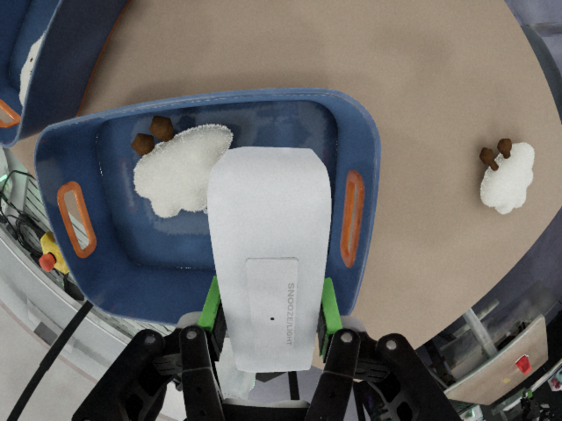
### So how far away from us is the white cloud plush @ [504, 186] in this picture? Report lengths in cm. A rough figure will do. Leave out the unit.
21

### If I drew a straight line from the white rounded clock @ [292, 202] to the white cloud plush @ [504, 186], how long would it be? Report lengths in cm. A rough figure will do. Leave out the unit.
28

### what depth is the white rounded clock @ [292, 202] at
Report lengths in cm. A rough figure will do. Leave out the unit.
9

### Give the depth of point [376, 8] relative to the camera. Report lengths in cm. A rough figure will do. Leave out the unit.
18

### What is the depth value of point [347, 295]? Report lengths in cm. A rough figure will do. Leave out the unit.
21

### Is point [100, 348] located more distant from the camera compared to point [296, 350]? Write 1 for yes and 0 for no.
1

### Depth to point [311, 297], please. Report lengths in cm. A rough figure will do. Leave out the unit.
11

